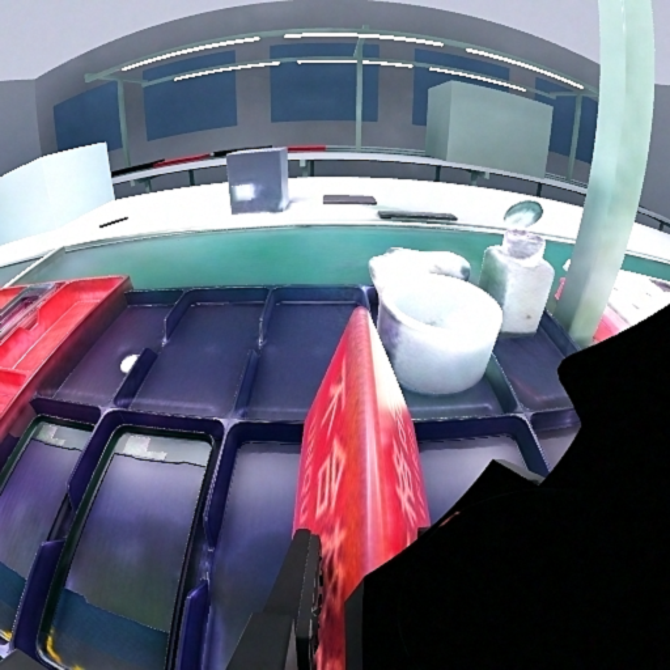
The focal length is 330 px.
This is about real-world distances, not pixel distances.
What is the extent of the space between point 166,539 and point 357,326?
14.9 cm

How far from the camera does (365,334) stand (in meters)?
0.111

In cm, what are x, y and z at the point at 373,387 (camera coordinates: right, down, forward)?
(1.1, 1.5, 9.1)

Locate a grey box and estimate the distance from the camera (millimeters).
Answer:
(253,190), 604 millimeters

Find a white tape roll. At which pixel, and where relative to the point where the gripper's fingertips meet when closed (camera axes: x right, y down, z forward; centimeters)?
(440, 343), offset (5.8, -5.0, 13.1)

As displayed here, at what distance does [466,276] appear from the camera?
29.3cm

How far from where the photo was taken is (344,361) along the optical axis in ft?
0.381

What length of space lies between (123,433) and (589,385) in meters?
0.245

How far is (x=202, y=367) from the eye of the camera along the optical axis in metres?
0.251

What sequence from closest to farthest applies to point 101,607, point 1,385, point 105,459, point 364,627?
point 364,627, point 101,607, point 105,459, point 1,385

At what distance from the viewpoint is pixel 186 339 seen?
281 millimetres

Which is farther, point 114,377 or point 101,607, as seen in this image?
point 114,377

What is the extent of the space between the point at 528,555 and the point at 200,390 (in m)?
0.245

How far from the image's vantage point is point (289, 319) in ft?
1.011

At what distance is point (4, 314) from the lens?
0.285 metres

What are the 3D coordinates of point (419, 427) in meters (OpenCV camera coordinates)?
(0.051, 0.056, 0.189)

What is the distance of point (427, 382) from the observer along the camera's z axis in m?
0.222

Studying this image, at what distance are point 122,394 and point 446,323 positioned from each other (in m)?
0.275

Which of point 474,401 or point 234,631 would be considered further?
point 474,401
